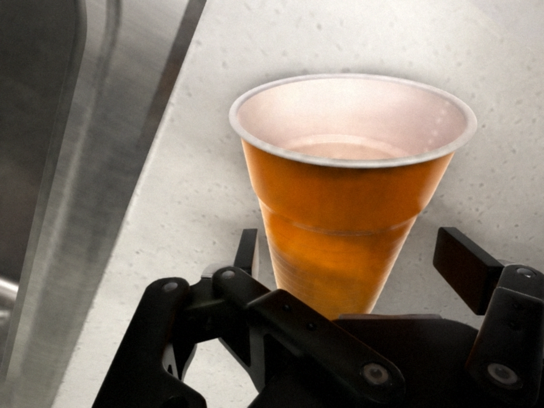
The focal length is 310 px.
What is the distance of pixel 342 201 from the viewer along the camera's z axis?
0.332ft

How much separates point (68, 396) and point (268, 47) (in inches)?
14.17

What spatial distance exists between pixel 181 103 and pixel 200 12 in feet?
0.147

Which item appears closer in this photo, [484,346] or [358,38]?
[484,346]

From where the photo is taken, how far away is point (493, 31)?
15.1 centimetres

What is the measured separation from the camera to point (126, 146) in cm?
17.6

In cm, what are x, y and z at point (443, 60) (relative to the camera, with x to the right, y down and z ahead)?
(8.6, -7.3, 15.7)

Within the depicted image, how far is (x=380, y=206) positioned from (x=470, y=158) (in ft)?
0.380

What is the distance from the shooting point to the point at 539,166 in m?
0.184

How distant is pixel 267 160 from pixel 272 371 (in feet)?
0.216

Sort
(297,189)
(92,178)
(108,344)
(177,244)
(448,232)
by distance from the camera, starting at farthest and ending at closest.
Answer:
(108,344), (177,244), (92,178), (448,232), (297,189)

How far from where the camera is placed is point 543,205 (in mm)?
197

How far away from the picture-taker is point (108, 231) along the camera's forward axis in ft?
0.674

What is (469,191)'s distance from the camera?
0.631 feet

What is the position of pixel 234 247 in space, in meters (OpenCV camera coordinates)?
(-0.026, 0.030, 0.214)

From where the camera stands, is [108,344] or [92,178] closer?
[92,178]

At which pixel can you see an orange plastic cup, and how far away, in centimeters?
(317, 169), 9.5 centimeters

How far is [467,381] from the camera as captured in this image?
2.54 inches
